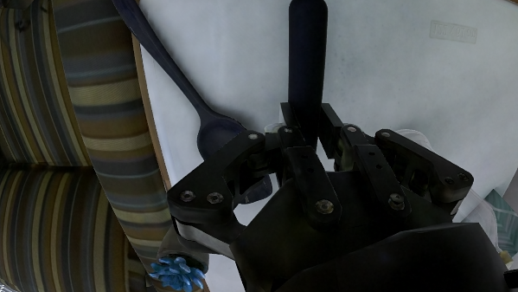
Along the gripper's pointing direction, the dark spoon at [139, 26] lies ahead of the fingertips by 3.7 centimeters.
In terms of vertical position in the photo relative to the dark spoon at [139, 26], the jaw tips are further down.
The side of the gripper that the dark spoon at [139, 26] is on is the left.
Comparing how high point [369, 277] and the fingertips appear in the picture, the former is lower.
